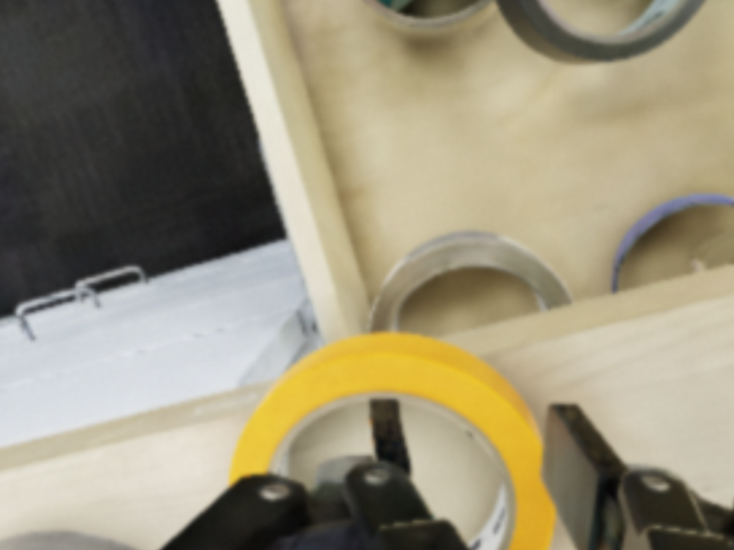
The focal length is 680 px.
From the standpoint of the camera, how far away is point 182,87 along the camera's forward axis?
110.0 cm

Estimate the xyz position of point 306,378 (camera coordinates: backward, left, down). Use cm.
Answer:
(-20.9, 1.9, 3.3)

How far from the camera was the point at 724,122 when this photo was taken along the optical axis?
353mm

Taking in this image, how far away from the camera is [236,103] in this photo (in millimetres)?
1096

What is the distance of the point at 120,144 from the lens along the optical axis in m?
1.125

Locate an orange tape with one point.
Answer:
(325,381)

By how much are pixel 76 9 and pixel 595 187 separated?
0.992 m

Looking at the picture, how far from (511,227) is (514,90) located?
0.070 meters

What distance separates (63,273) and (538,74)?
3.368 feet

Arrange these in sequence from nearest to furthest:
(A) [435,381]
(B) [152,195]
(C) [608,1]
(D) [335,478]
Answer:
(D) [335,478], (A) [435,381], (C) [608,1], (B) [152,195]

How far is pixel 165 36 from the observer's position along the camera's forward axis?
42.83 inches

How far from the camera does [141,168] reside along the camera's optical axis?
3.704 feet

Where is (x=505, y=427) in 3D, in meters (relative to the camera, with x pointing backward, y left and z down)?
(-0.206, -0.043, 0.048)

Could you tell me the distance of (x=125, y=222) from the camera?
3.767ft

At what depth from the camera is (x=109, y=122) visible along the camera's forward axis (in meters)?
1.120

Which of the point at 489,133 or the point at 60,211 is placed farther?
the point at 60,211

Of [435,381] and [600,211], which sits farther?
[600,211]

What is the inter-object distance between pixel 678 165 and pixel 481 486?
0.213 m
